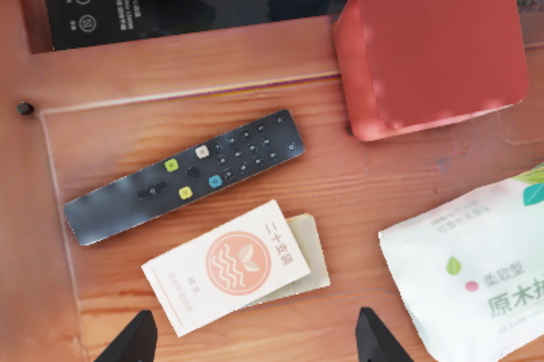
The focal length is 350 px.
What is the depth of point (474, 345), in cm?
20.9
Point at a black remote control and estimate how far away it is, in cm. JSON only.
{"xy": [215, 159], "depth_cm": 25.1}
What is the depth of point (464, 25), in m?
0.204
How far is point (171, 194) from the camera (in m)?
0.252
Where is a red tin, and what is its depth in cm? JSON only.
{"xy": [422, 23], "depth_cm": 20.3}
